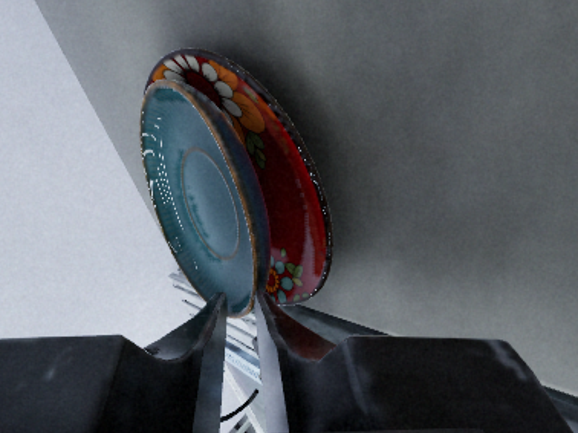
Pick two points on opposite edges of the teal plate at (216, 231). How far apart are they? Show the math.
Actual span ≈ 12.5 cm
Opposite edges: (168, 79), (246, 315)
Span in the image = √((246 − 168)² + (315 − 79)²) = 249 px
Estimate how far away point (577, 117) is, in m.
0.08
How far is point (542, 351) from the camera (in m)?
0.12
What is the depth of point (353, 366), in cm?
3.4
